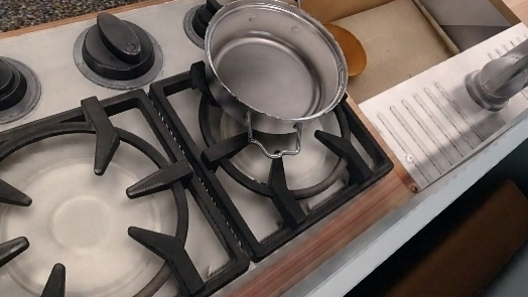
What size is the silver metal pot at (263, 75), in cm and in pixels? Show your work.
True span ≈ 9.6 cm
Edges: (219, 10), (317, 117)
Span in pixels = √((317 - 219)² + (117 - 10)²) = 145 px
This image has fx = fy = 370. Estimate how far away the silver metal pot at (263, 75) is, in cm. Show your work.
Depth = focal length · true span / span in pixels = 370 · 9.6 / 145 = 24.5 cm
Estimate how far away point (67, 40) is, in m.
0.257
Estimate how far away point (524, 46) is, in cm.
34.3
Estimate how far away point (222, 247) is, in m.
0.230
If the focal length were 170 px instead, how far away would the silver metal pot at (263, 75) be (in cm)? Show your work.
Depth = focal length · true span / span in pixels = 170 · 9.6 / 145 = 11.3 cm
